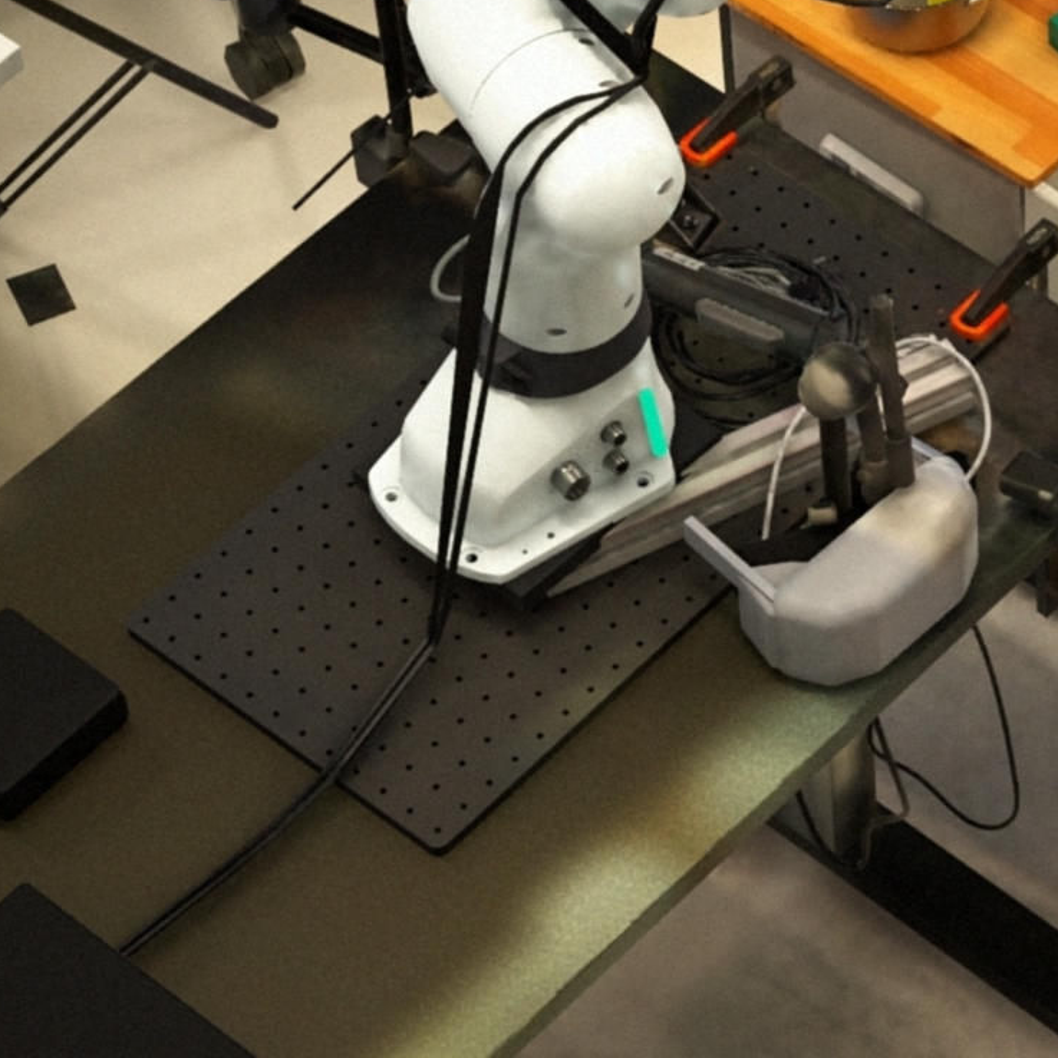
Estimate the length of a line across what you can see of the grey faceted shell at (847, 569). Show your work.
True size ~ 17.4 cm
Endpoints: (739, 610), (977, 521)
Size in the image = sqrt((977 - 739)**2 + (610 - 521)**2) = 254 px
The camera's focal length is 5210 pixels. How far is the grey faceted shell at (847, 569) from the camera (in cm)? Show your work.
Depth = focal length * true size / size in the image = 5210 * 17.4 / 254 = 356.9 cm
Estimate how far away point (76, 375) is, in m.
4.71
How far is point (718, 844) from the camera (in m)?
3.50
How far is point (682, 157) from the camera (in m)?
3.89
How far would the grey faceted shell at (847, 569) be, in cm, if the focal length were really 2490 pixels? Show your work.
Depth = focal length * true size / size in the image = 2490 * 17.4 / 254 = 170.6 cm
